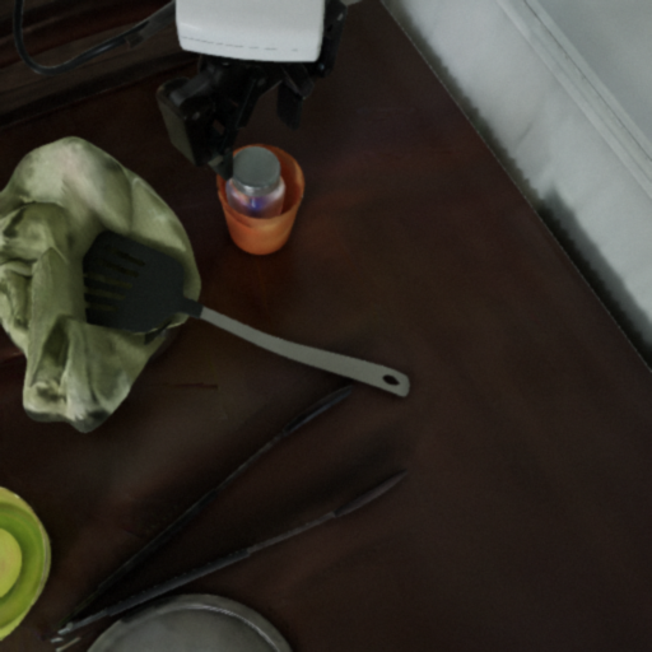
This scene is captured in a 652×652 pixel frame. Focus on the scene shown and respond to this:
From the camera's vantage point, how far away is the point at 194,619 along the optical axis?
1.561ft

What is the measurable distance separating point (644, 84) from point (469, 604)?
462 millimetres

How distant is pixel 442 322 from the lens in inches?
23.26

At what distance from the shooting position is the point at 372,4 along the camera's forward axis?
721 millimetres

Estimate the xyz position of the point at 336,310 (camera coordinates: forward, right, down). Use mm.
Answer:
(582, 11, -16)

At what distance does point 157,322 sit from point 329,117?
331 mm

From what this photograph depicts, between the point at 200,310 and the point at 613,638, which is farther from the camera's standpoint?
the point at 613,638

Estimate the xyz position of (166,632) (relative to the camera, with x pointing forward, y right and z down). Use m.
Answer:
(0.470, -0.126, 0.241)

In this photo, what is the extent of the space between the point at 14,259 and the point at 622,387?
56.2 cm

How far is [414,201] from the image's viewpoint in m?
0.634

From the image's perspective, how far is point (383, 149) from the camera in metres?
0.652

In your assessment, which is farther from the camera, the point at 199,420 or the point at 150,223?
the point at 199,420

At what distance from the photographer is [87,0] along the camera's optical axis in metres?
0.621

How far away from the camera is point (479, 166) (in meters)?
0.660

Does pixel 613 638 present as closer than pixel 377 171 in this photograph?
Yes

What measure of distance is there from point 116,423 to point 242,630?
20.2cm

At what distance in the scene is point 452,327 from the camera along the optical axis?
59.0 centimetres
